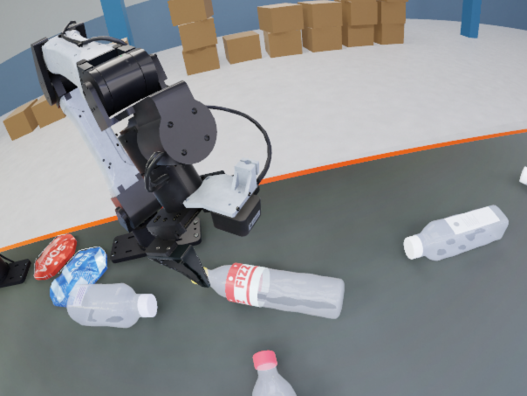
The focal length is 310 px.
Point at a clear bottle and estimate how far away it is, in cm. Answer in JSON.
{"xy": [320, 302], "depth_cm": 41.6}
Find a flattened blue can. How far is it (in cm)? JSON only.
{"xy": [92, 270], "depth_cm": 53.8}
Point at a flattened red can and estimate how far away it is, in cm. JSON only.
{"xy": [45, 269], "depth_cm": 54.3}
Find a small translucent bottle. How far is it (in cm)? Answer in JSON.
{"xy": [115, 298], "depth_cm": 42.4}
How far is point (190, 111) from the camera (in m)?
0.247
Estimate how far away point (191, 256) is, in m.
0.322
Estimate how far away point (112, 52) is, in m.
0.280
